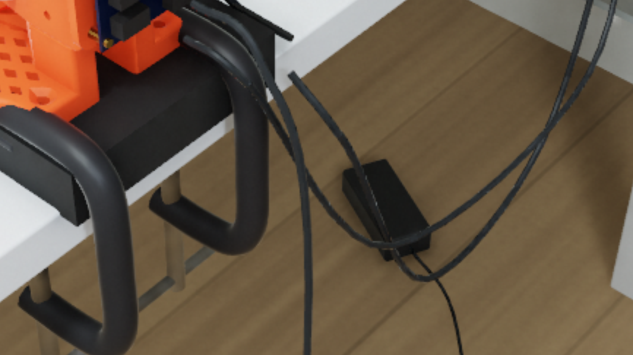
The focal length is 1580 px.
Who is nearer to the camera, pixel x=205, y=196 or the cords at x=475, y=240?
cords at x=475, y=240

Give me the depth of pixel x=236, y=308. [metres] Leave out the unit.
1.56

For this image, is pixel x=208, y=262 less than 1 meter away from the camera?
Nope

Which of pixel x=225, y=222 and pixel x=342, y=72 is at the greater distance from the camera?
pixel x=342, y=72

From the camera's point of view, is pixel x=391, y=260 more than 2 meters away?
Nope

How far from the camera would you say pixel x=323, y=231 is in metres? Leave out the unit.
1.64

